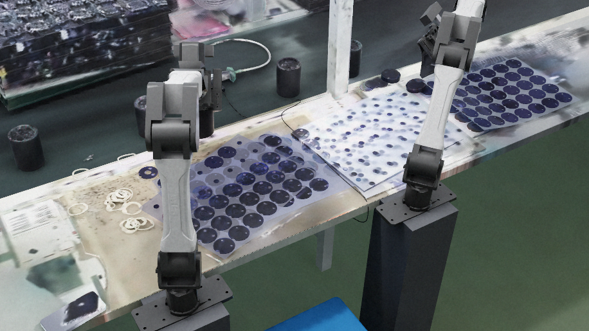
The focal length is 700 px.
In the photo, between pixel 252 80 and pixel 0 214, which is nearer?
pixel 0 214

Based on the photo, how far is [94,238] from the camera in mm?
1549

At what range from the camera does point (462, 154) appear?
5.947 ft

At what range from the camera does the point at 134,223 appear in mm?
1584

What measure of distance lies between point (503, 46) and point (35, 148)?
1.467 metres

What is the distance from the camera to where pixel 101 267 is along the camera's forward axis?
4.879ft

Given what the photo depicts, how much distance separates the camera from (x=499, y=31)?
239.2cm

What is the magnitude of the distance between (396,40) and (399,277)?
923 mm

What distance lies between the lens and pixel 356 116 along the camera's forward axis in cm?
191.3

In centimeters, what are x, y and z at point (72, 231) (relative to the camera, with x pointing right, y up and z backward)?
(-50.0, -14.9, -156.6)

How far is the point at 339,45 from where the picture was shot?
1.893m

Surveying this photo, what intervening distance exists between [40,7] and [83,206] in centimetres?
70.4

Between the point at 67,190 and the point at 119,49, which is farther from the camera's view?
the point at 119,49

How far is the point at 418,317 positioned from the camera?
1862 millimetres

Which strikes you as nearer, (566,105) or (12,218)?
(12,218)

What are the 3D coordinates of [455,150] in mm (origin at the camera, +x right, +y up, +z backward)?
(421, 39, -1825)

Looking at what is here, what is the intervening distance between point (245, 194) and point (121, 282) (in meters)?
0.362

